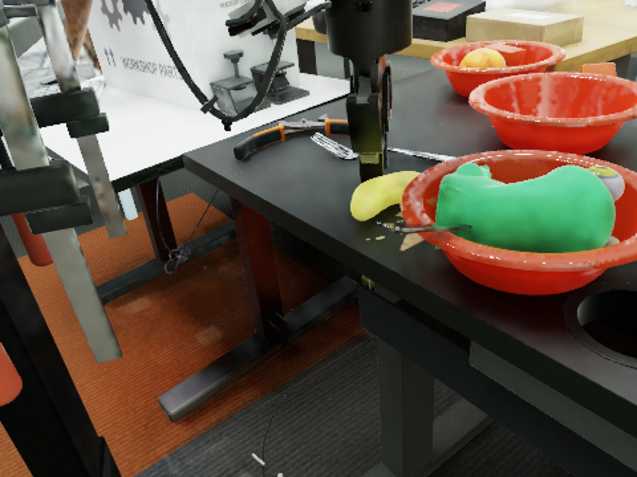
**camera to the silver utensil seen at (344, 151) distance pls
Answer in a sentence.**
The distance between the lens and the silver utensil seen at (344, 151) is 61.0 cm.

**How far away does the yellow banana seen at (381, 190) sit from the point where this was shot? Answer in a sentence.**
From where the picture was taken, the yellow banana seen at (381, 190) is about 46.8 cm away.

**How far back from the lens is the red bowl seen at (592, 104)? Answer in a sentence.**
From where the picture was taken, the red bowl seen at (592, 104) is about 60.6 cm away.

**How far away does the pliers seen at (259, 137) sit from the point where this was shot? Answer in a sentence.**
The image puts the pliers seen at (259, 137) at a depth of 65.1 cm.

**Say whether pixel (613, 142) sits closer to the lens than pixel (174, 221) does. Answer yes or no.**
Yes.

